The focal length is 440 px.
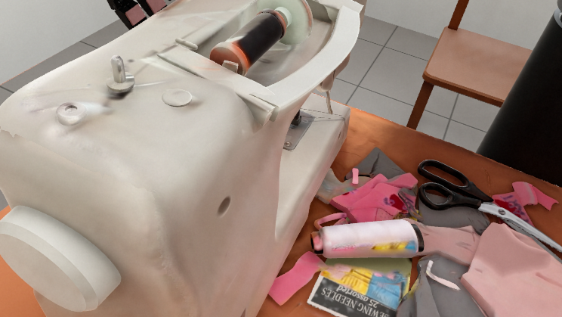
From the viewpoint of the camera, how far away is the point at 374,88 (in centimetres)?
213.5

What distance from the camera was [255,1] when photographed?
321 mm

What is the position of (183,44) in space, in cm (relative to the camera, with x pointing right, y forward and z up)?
(-5.8, 26.3, 6.8)

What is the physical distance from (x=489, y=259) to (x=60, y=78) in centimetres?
46.1

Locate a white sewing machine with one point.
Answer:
(165, 236)

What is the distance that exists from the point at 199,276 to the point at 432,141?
0.507 m

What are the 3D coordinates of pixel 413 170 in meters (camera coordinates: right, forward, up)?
(0.183, 0.612, -0.016)

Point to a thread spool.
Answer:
(251, 33)

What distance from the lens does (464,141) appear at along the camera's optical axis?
75.66 inches

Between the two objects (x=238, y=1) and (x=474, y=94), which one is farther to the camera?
(x=474, y=94)

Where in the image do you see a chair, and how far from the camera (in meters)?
(452, 70), 1.465 meters

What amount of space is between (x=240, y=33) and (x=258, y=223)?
0.440ft

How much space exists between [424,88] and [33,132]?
4.713 feet

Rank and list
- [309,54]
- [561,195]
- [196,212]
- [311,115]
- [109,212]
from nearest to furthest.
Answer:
[109,212] → [196,212] → [309,54] → [311,115] → [561,195]

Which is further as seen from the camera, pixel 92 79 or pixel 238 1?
pixel 238 1

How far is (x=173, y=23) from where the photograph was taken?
11.13 inches

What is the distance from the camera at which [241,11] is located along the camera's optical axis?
1.006 feet

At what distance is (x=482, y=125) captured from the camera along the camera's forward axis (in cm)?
202.0

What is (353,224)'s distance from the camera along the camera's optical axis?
0.490 m

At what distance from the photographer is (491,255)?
0.498 meters
